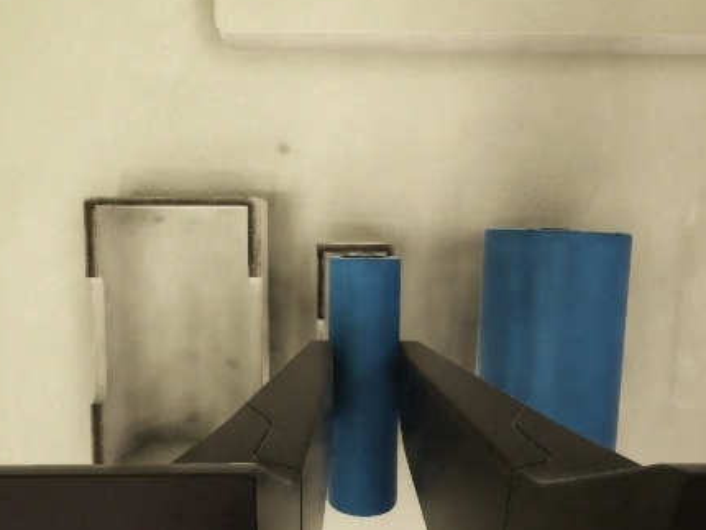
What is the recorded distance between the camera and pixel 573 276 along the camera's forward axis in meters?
0.117

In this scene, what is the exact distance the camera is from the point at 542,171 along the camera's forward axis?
148 mm

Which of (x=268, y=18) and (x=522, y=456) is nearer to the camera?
(x=522, y=456)

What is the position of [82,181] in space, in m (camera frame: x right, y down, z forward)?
(-0.070, -0.022, 0.139)

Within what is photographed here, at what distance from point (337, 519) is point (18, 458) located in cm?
8.8

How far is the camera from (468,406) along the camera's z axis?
0.251ft

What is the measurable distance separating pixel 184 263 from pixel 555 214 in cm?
10.0

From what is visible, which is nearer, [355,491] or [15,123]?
[355,491]

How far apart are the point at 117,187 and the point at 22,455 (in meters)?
0.077

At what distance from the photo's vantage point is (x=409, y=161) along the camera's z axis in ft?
0.476

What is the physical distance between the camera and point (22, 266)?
0.140 metres

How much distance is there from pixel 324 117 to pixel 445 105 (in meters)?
0.032

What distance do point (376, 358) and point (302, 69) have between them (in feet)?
0.264

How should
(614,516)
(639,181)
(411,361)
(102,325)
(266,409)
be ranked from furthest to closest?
1. (639,181)
2. (102,325)
3. (411,361)
4. (266,409)
5. (614,516)

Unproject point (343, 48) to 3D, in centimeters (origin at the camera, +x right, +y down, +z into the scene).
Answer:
(-0.2, -5.5, 13.9)

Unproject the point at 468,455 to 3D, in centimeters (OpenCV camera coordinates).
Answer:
(1.5, 2.5, 7.1)

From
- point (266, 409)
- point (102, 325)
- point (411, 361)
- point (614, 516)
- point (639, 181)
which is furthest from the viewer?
point (639, 181)

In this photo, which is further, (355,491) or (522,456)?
(355,491)

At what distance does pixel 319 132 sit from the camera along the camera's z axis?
143 mm

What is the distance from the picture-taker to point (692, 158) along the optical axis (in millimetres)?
151

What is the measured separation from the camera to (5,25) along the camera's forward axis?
13.5 cm

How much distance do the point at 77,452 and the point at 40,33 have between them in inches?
4.34

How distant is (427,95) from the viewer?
144 millimetres
